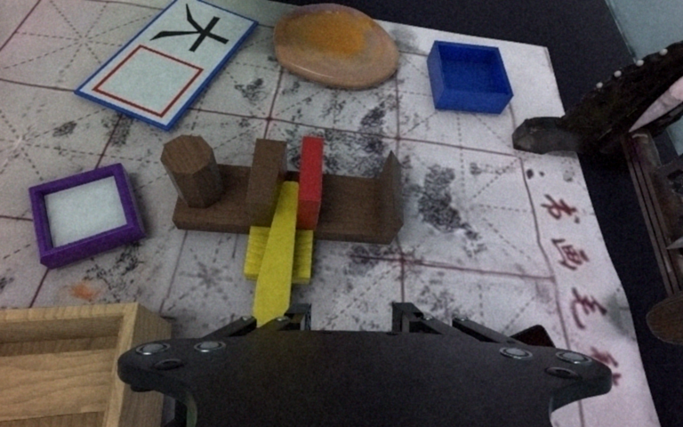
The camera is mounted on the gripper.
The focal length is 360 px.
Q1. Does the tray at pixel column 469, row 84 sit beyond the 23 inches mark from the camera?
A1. No

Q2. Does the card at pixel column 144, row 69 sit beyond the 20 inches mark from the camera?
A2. No

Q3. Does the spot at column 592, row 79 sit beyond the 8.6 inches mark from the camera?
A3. Yes

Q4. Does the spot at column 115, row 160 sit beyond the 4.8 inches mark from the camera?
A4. Yes

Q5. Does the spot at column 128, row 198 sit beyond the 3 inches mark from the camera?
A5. Yes

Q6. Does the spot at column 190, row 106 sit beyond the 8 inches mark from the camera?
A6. Yes

